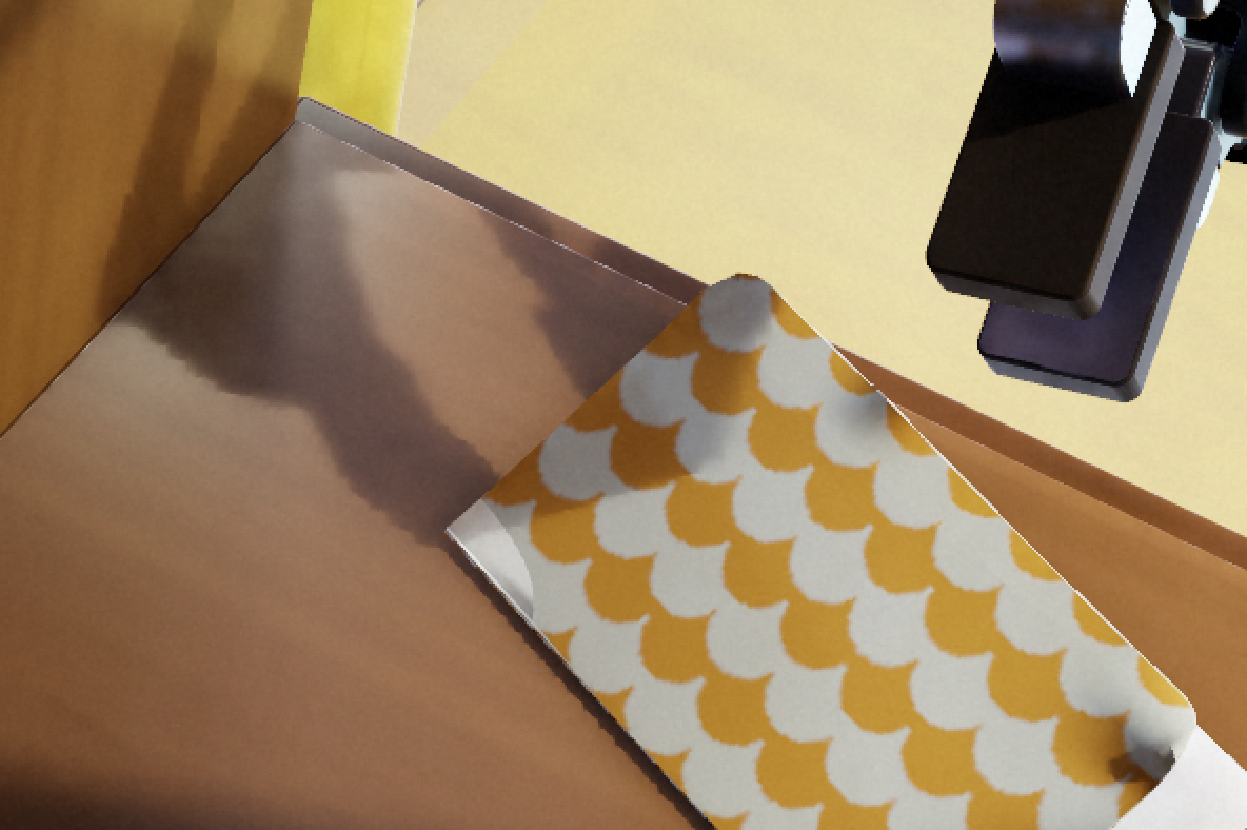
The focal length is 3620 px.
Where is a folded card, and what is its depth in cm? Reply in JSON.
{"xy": [812, 689], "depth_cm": 45.1}
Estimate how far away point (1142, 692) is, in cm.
44.1
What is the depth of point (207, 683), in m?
0.447
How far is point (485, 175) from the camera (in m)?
2.238
